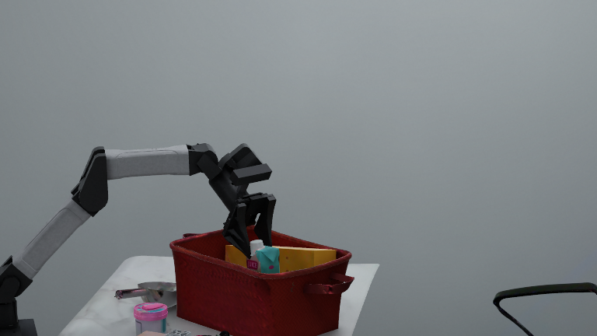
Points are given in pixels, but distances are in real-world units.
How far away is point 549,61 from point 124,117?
1.199 meters

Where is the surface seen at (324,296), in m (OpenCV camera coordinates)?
(0.056, 0.279, 4.508)

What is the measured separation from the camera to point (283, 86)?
5752mm

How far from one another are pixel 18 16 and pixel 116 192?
0.568 meters

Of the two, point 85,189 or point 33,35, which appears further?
point 33,35

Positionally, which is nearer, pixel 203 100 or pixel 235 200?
pixel 235 200

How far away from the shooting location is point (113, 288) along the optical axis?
4.863 meters

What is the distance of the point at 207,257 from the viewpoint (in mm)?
4513

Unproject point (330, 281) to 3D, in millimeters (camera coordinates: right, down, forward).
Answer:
(70, 247, 4505)

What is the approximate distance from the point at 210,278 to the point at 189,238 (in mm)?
161

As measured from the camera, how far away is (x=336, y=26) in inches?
223.95

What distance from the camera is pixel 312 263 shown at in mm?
4524

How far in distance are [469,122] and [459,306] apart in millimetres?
531

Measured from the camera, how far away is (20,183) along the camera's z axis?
5939 mm

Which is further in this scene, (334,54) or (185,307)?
(334,54)

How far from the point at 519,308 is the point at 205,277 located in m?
1.506

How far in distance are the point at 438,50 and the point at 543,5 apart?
313 mm

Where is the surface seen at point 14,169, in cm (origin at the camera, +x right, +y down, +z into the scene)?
(-81.1, 0.3, 593.2)

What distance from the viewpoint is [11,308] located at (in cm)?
453.6

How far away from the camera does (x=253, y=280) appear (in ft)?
14.492

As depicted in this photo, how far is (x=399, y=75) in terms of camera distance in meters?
5.694
